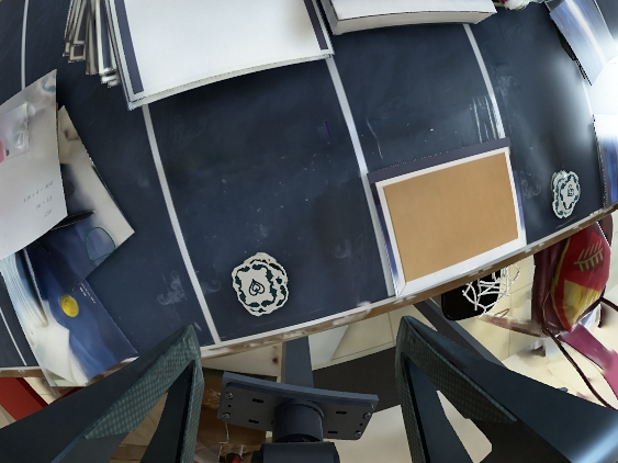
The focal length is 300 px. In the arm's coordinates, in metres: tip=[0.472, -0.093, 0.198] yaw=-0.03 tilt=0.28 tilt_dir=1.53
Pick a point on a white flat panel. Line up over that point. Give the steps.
White flat panel: pixel (203, 82)
Spot straight below the gripper: (291, 230)
Gap right in the picture ≈ -0.073 m
Gap up in the picture ≈ 0.148 m
Picture right, in the arm's axes = (cos(yaw), sin(yaw)) = (cos(-0.03), sin(-0.03)) = (1.000, -0.030)
Picture up, in the arm's axes = (-sin(yaw), cos(yaw)) = (0.030, 1.000)
Move = gap right · picture right + gap up · picture up = -0.073 · (1.000, -0.030) + 0.148 · (0.030, 1.000) = (-0.069, 0.150) m
New position = tip + move = (0.472, -0.093) + (-0.069, 0.150) = (0.403, 0.057) m
Distance to move = √((-0.069)² + 0.150²) = 0.165 m
Lined up to begin with (within 0.02 m)? 0.165 ≥ 0.02, so no
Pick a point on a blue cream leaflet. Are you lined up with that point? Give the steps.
Blue cream leaflet: pixel (82, 180)
Spot straight below the gripper: (291, 230)
Gap right in the picture ≈ -0.262 m
Gap up in the picture ≈ 0.076 m
Picture right, in the arm's axes = (cos(yaw), sin(yaw)) = (cos(-0.03), sin(-0.03)) = (1.000, -0.030)
Picture up, in the arm's axes = (-sin(yaw), cos(yaw)) = (0.030, 1.000)
Move = gap right · picture right + gap up · picture up = -0.262 · (1.000, -0.030) + 0.076 · (0.030, 1.000) = (-0.260, 0.084) m
New position = tip + move = (0.472, -0.093) + (-0.260, 0.084) = (0.212, -0.009) m
Distance to move = √((-0.260)² + 0.084²) = 0.273 m
Lined up (within 0.02 m)? 0.273 ≥ 0.02, so no
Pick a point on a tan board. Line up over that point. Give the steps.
Tan board: pixel (453, 203)
Spot straight below the gripper: (291, 230)
Gap right in the picture ≈ 0.196 m
Gap up in the picture ≈ 0.025 m
Picture right, in the arm's axes = (cos(yaw), sin(yaw)) = (cos(-0.03), sin(-0.03)) = (1.000, -0.030)
Picture up, in the arm's axes = (-sin(yaw), cos(yaw)) = (0.030, 1.000)
Move = gap right · picture right + gap up · picture up = 0.196 · (1.000, -0.030) + 0.025 · (0.030, 1.000) = (0.197, 0.019) m
New position = tip + move = (0.472, -0.093) + (0.197, 0.019) = (0.669, -0.074) m
Distance to move = √(0.197² + 0.019²) = 0.198 m
Lined up to begin with (within 0.02 m)? 0.198 ≥ 0.02, so no
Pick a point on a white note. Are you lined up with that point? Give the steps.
White note: pixel (12, 225)
Spot straight below the gripper: (291, 230)
Gap right in the picture ≈ -0.359 m
Gap up in the picture ≈ 0.031 m
Picture right, in the arm's axes = (cos(yaw), sin(yaw)) = (cos(-0.03), sin(-0.03)) = (1.000, -0.030)
Picture up, in the arm's axes = (-sin(yaw), cos(yaw)) = (0.030, 1.000)
Move = gap right · picture right + gap up · picture up = -0.359 · (1.000, -0.030) + 0.031 · (0.030, 1.000) = (-0.358, 0.042) m
New position = tip + move = (0.472, -0.093) + (-0.358, 0.042) = (0.114, -0.051) m
Distance to move = √((-0.358)² + 0.042²) = 0.360 m
Lined up (within 0.02 m)? 0.360 ≥ 0.02, so no
